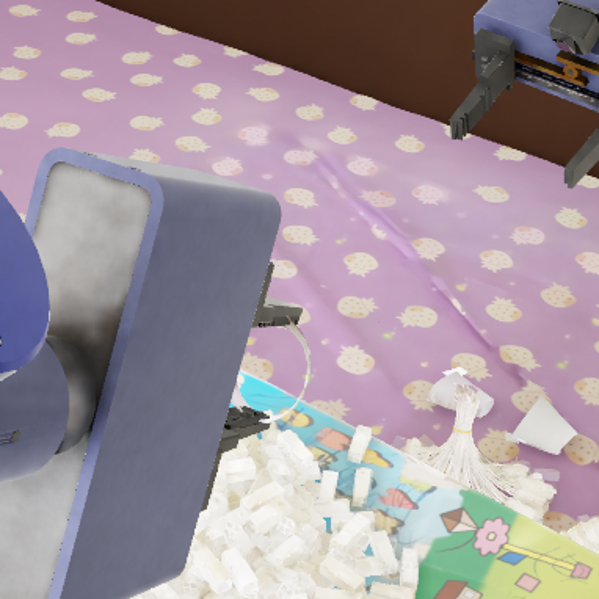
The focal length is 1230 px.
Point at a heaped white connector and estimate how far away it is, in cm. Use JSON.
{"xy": [352, 533], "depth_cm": 73.2}
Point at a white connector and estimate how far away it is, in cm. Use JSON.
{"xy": [276, 468], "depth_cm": 75.8}
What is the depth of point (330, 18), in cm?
182.0
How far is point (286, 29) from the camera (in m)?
1.87
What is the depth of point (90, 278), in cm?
37.5
